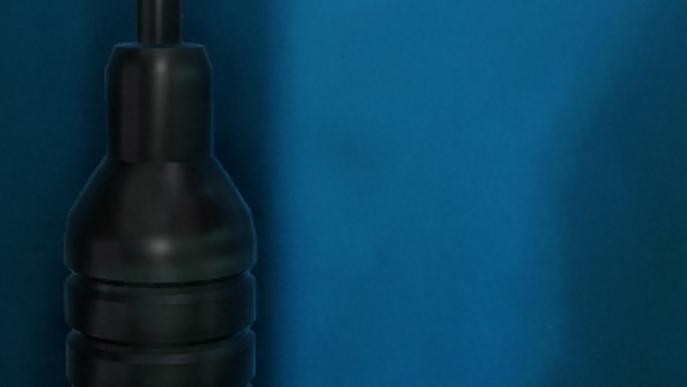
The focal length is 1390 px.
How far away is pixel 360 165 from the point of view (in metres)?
0.119

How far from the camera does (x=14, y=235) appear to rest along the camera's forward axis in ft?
0.392

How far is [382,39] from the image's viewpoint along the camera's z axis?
4.62 inches

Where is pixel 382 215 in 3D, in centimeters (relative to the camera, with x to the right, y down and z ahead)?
(0.3, 0.2, 12.0)

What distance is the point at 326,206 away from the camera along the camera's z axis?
120 mm

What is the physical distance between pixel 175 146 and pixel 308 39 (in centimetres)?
1.8

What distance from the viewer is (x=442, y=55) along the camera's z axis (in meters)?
0.118

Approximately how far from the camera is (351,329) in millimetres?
122

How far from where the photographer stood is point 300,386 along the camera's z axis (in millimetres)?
123

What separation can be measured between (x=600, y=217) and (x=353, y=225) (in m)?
0.021

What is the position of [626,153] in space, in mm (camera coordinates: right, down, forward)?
(24, -3, 120)

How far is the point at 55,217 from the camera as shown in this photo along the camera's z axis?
0.391 ft

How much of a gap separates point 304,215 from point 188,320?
0.74 inches

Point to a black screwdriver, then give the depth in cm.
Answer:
(144, 227), 10.4 cm
